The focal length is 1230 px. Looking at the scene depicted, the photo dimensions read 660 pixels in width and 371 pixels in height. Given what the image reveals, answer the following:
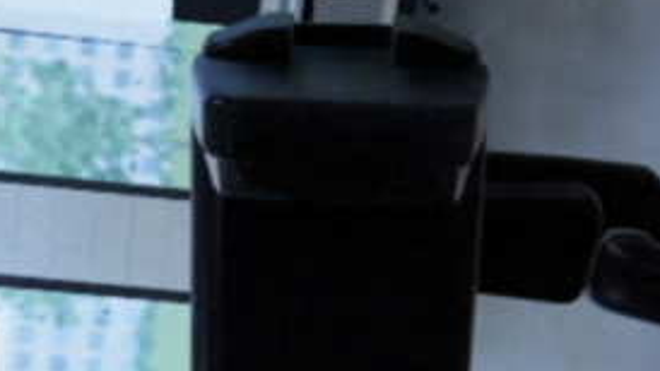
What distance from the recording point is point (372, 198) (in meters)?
0.14

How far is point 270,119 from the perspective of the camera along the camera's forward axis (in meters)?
0.14

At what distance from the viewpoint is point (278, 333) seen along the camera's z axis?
16.4 cm

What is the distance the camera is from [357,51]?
0.16 m

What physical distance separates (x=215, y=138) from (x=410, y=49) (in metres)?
0.03

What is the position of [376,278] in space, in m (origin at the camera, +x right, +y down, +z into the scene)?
(0.006, 0.012, 0.162)

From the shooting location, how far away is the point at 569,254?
20.1 cm

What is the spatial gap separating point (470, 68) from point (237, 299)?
0.04 m

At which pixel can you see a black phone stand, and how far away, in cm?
(338, 193), 14.1 cm

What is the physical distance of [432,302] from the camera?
163 millimetres

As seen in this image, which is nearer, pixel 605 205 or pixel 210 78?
pixel 210 78

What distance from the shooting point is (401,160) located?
0.14 meters

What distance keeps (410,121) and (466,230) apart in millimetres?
28

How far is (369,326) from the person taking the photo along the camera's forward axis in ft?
0.54

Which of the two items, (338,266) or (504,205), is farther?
(504,205)

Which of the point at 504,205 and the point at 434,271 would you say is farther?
the point at 504,205

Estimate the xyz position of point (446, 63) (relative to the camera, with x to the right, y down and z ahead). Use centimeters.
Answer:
(1.5, -1.5, 15.4)

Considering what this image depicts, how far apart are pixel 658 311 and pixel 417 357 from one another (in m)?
0.05
